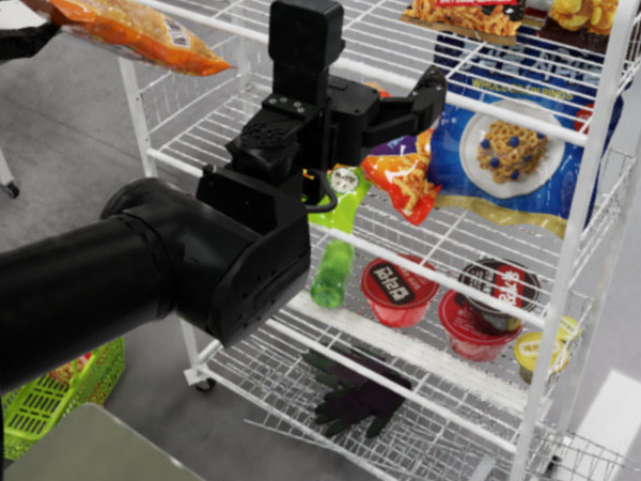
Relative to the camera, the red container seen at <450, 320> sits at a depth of 1.22 m.
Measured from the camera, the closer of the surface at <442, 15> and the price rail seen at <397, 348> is the surface at <442, 15>.
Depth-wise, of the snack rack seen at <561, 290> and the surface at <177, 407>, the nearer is the snack rack seen at <561, 290>.
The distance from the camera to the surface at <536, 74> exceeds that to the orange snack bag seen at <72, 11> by 0.20 m.
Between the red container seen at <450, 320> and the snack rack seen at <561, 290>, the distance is 0.35 m.
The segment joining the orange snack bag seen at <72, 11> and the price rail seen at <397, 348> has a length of 0.73 m.
